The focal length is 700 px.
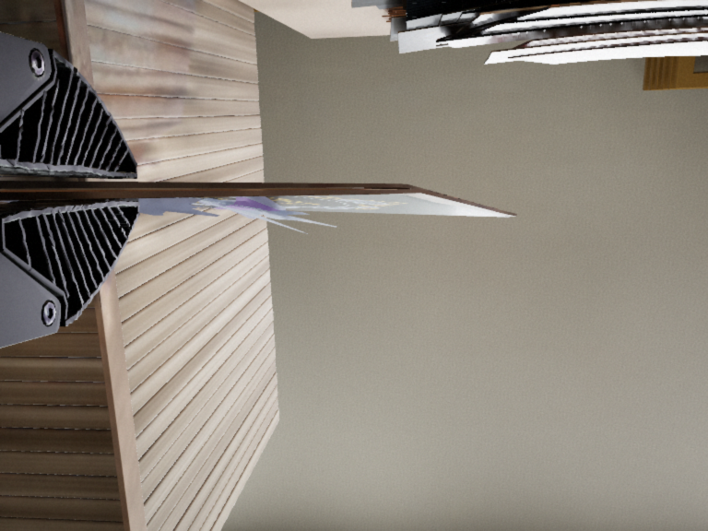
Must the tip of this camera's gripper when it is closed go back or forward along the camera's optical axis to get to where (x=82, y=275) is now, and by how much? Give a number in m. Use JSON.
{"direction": "back", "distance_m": 0.033}

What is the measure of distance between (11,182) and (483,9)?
544 millimetres

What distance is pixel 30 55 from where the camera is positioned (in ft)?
0.45

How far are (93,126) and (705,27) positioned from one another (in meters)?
0.66

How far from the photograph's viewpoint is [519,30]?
0.66 meters

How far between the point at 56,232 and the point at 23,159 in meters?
0.02

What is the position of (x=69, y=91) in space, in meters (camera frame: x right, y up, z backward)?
(-0.063, 0.039, -0.154)

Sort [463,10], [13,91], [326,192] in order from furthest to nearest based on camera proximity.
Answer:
[463,10]
[326,192]
[13,91]

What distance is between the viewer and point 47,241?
0.476 ft

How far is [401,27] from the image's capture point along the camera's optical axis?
2.888 ft

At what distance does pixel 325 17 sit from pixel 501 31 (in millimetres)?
912

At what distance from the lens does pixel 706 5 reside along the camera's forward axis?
0.61 m

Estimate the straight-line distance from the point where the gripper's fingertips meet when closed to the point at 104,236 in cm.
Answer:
2.8

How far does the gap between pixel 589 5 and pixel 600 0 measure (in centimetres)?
3.4

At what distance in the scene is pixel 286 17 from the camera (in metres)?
1.50

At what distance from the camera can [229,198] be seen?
1.381 ft

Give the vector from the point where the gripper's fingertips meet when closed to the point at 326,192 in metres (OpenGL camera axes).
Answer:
(0.061, 0.005, -0.054)

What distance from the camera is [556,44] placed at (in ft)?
2.26

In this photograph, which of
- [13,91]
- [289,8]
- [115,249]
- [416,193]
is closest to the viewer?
[13,91]

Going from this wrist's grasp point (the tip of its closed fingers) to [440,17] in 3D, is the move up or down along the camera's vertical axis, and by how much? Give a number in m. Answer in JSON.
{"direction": "up", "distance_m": 0.213}

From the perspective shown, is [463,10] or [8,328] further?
[463,10]

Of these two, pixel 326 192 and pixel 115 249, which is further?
pixel 326 192

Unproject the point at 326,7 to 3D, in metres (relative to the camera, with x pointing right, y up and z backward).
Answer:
(-0.054, 0.510, -1.376)

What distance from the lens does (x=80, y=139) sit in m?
0.16

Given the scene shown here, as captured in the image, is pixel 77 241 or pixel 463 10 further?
pixel 463 10

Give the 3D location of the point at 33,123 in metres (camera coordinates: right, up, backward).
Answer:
(-0.065, 0.029, -0.140)

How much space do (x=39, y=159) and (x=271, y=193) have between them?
87mm
